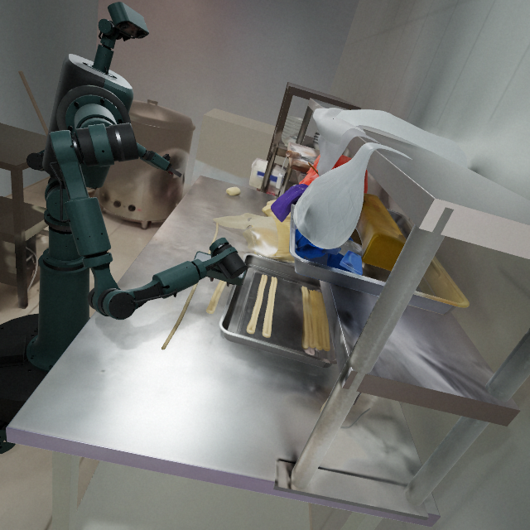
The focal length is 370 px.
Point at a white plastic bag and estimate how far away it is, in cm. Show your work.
Location: (329, 224)
Edges: (307, 239), (380, 144)
Size in pixels = sqrt((380 - 307)^2 + (239 - 144)^2) = 120 px
Real size ≈ 21.9 cm
Distance = focal length * real size / size in pixels = 370 * 21.9 / 120 = 67.5 cm
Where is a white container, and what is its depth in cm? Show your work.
Location: (257, 173)
Edges: (253, 187), (261, 159)
Size in pixels = sqrt((261 - 253)^2 + (187 - 159)^2) = 29 px
Real size ≈ 19.3 cm
Distance = focal length * real size / size in pixels = 370 * 19.3 / 29 = 246.2 cm
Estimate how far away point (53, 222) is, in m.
1.133
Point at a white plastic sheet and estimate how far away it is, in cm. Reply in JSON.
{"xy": [345, 129], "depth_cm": 83.1}
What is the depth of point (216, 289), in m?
1.182
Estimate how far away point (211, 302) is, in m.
1.112
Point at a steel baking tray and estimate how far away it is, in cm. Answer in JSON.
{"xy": [282, 319], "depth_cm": 114.9}
